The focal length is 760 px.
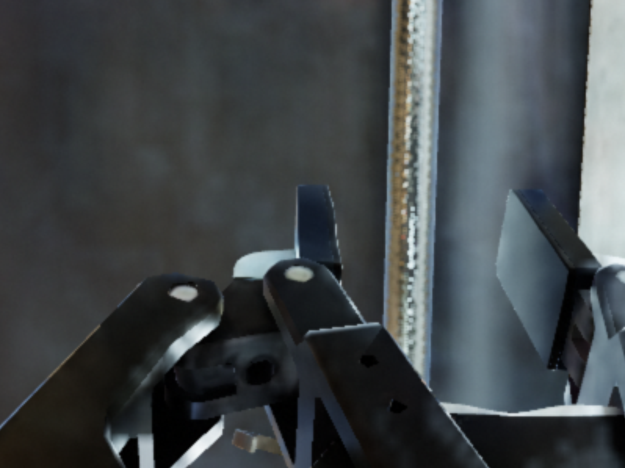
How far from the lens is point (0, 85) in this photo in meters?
0.365

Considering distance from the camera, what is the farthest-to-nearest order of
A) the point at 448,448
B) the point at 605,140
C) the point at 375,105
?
the point at 375,105 → the point at 605,140 → the point at 448,448

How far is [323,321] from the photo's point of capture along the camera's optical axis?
0.111 m

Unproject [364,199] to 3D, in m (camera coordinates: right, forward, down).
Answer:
(0.017, 0.261, -0.012)

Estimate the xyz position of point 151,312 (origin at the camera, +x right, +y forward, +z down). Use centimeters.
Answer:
(-2.4, 11.2, 1.2)

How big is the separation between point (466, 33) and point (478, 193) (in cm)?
4.9

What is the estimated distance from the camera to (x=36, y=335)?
0.366 m

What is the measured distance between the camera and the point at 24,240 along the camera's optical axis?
1.196 ft

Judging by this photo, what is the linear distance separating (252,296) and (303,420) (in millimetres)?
27

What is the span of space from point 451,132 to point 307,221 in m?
0.110

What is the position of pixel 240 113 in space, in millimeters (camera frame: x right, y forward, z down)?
(-28, 287, -46)

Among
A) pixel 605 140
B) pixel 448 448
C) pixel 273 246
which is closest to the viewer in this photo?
pixel 448 448

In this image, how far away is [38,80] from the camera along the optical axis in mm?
349

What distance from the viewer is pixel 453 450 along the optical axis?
0.083 m

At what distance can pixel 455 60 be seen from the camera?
24.0 centimetres

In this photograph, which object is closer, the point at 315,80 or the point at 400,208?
the point at 400,208

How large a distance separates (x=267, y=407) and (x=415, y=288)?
9.4cm

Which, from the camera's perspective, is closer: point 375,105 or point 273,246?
point 375,105

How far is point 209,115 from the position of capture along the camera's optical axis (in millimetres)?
295

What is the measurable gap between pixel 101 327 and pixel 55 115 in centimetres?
26.2

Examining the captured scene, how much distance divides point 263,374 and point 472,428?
4.0 centimetres

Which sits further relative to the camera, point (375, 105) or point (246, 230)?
point (246, 230)

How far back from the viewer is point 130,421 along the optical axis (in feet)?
0.318
